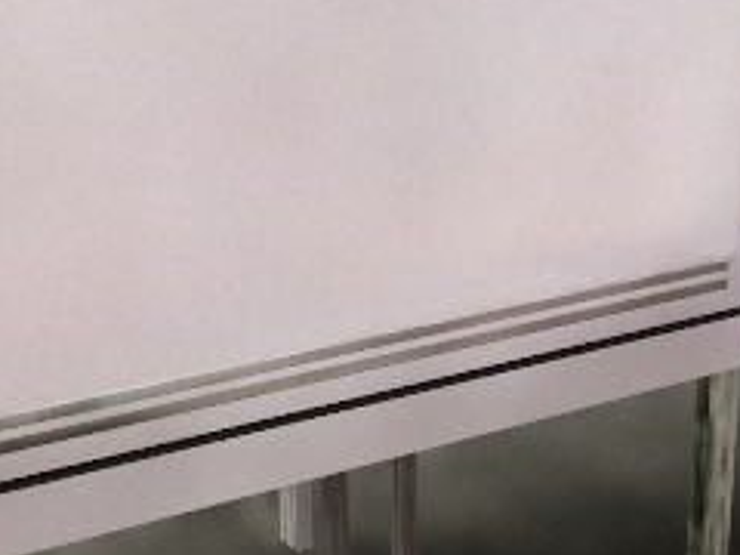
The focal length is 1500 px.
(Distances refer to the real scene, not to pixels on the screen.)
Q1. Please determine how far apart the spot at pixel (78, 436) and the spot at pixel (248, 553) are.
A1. 1.45 m.

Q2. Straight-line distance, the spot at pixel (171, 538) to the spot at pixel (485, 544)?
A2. 0.54 m.

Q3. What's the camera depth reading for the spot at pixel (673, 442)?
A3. 3.01 m.

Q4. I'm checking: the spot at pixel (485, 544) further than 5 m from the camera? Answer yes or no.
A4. No.

